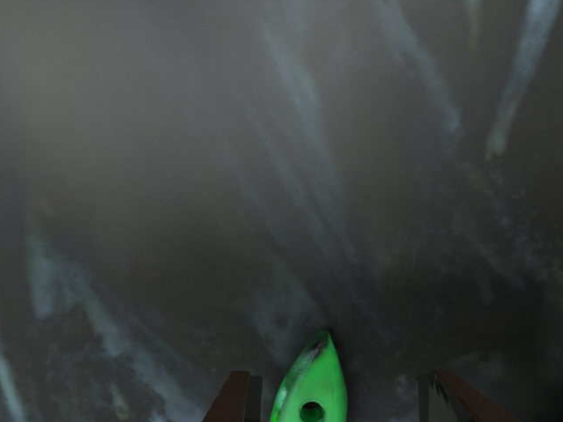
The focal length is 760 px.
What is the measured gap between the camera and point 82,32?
0.21m

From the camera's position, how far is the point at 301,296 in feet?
0.75

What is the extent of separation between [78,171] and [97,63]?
0.03 meters

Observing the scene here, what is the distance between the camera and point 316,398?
224 millimetres

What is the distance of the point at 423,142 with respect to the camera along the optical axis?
220 mm

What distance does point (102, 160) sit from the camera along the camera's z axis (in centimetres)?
22.0

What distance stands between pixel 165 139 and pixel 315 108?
0.04 m

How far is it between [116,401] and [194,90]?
0.10 meters

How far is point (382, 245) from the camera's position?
226mm

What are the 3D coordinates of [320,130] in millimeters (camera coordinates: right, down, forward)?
(11, -23, 219)

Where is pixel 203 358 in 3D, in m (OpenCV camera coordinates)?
(-0.024, 0.045, 0.232)

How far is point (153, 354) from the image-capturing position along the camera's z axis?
0.23 m

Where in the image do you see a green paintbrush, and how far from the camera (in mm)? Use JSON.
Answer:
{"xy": [296, 390], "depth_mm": 223}

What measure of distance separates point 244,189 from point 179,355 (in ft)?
0.18

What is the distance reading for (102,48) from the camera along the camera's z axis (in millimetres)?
214
